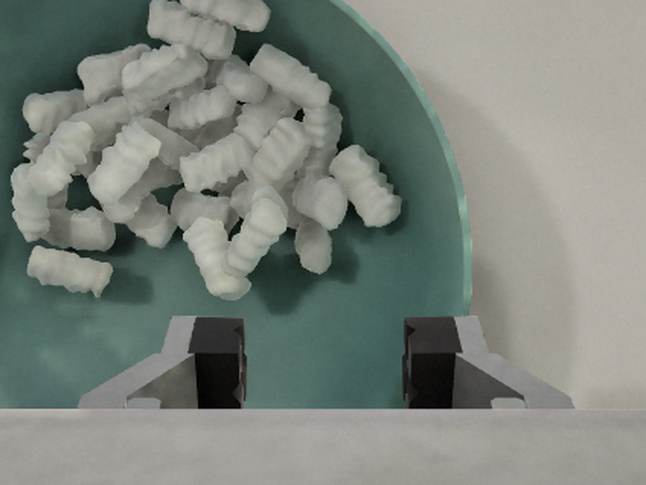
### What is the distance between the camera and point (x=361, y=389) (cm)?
~29.2 cm.

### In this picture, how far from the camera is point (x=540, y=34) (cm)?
~31.0 cm.

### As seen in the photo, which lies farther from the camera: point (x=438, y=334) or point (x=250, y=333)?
Point (x=250, y=333).

